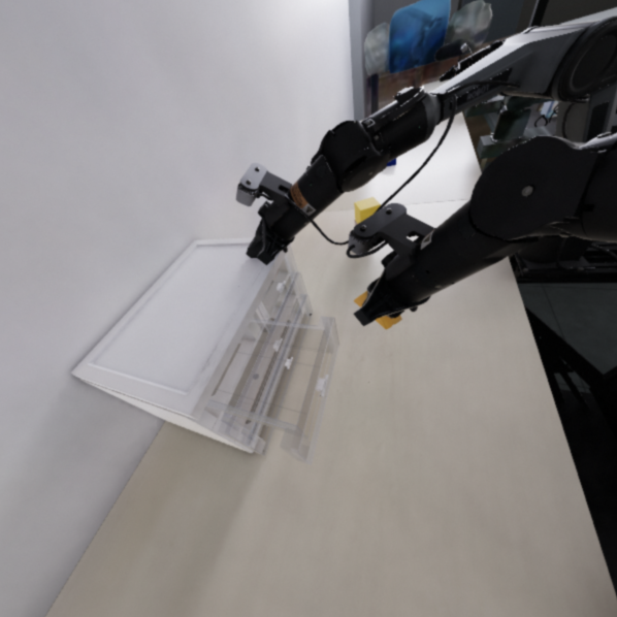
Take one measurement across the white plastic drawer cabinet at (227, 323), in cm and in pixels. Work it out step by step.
Physical span ≈ 29.9 cm
Edge pixels: (187, 429), (252, 258)
Span in pixels = sqrt((252 - 187)^2 + (429 - 258)^2) = 183 px
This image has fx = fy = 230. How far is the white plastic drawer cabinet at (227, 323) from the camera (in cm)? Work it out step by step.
Distance from the camera = focal length * physical span / span in pixels = 230 * 29.9 / 183 = 37.6 cm
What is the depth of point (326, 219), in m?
0.929
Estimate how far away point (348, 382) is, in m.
0.480
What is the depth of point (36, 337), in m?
0.325
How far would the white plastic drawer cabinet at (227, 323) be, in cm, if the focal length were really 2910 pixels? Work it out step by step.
Distance from the camera = focal length * physical span / span in pixels = 2910 * 29.9 / 183 = 475.5 cm
